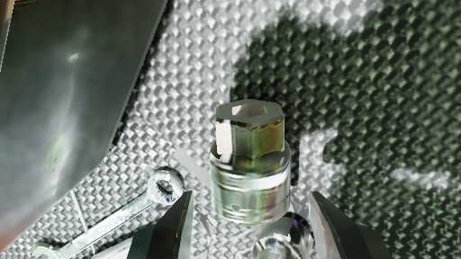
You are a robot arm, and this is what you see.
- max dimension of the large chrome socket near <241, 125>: 5 centimetres
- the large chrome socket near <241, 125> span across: 3 centimetres
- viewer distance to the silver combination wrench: 24 centimetres
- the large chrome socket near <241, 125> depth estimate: 15 centimetres
